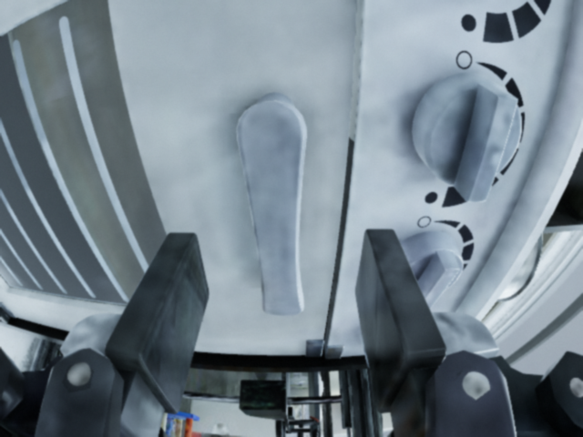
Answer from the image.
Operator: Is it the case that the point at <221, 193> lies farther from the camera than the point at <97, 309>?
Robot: No.
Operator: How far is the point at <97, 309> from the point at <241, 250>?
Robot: About 14.1 centimetres.
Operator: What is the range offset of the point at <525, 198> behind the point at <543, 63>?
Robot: That's about 3.9 centimetres.
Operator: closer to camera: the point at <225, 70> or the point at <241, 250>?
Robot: The point at <225, 70>, I think.
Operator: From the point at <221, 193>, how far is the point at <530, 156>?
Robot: Close to 13.6 centimetres.
